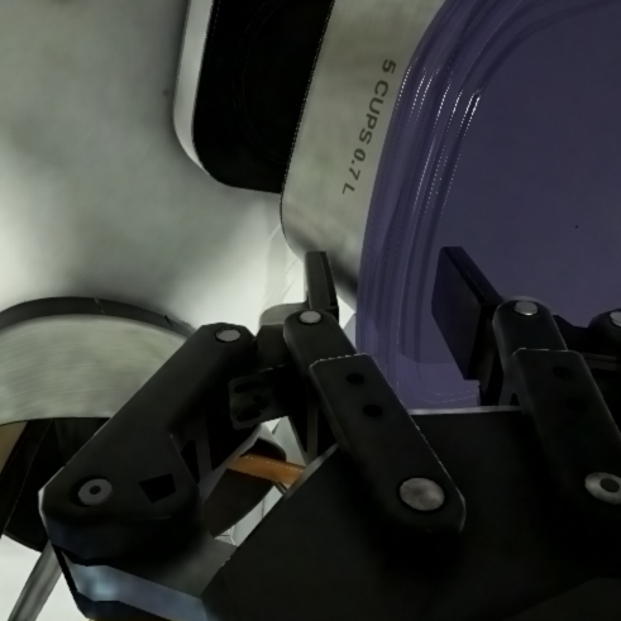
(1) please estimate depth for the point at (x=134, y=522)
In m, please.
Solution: 0.077 m or so.
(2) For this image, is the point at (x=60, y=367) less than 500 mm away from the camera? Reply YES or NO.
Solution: YES
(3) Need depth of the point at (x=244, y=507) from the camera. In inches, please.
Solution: Looks like 16.1 in.
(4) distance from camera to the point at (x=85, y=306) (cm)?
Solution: About 39.1 cm from the camera.
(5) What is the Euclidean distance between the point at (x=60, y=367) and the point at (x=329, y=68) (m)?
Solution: approx 0.212 m
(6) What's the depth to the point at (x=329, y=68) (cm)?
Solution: 22.4 cm, roughly.
